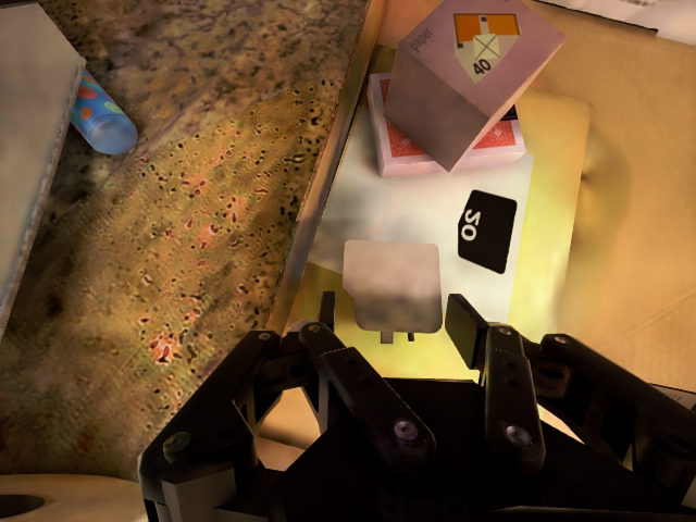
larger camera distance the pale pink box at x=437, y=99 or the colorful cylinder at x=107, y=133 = colorful cylinder
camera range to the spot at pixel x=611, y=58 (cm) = 25.8
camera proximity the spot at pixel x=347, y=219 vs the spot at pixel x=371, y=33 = spot at pixel x=347, y=219
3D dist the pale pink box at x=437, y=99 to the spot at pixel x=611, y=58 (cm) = 22.8
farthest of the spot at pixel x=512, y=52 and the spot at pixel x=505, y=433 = spot at pixel x=512, y=52
